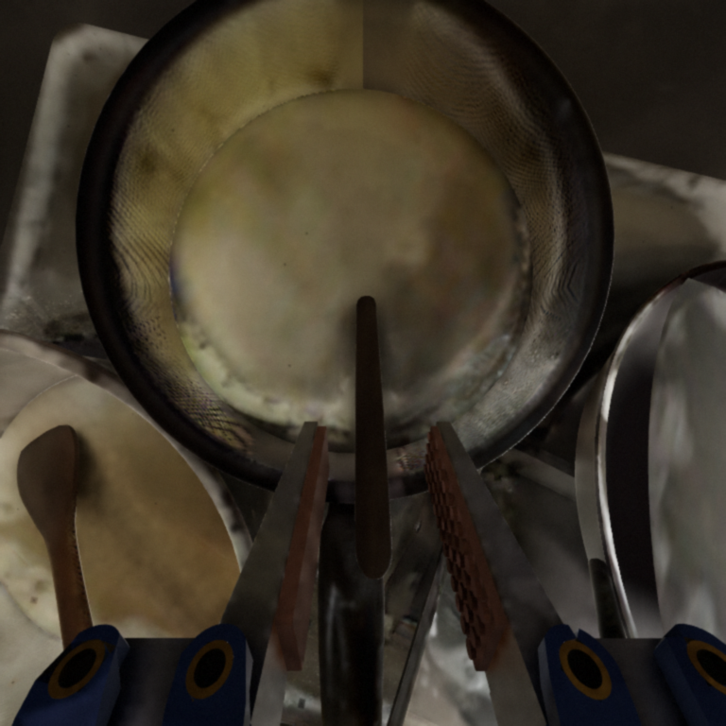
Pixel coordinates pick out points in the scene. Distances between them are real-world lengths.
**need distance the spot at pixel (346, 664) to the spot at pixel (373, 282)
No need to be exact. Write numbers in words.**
eighteen centimetres

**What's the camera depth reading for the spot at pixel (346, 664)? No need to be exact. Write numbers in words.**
thirteen centimetres

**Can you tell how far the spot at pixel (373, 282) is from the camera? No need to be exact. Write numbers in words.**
sixteen centimetres

